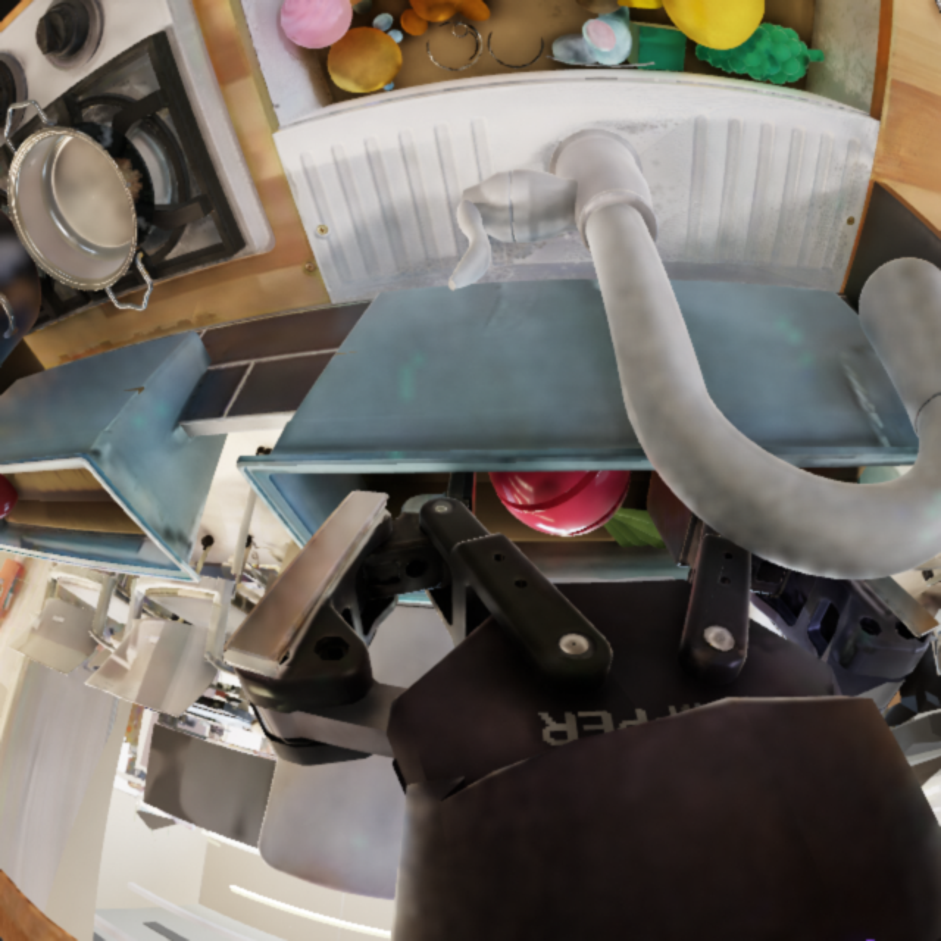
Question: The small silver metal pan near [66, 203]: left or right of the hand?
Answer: left

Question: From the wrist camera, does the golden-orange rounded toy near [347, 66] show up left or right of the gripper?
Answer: left

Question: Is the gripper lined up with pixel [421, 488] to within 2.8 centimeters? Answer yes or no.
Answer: no

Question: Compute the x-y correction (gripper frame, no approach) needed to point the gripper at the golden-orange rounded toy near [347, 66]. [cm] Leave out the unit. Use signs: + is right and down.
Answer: -10.9, -19.4

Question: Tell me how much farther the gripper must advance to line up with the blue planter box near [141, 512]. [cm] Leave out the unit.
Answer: 1.1

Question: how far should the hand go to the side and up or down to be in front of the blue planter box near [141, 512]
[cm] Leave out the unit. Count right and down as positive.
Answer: -19.4, +3.2

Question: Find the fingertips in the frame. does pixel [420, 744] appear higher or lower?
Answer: lower

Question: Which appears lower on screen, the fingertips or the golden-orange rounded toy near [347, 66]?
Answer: the fingertips

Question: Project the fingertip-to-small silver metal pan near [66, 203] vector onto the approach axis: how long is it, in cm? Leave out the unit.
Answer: 7.1

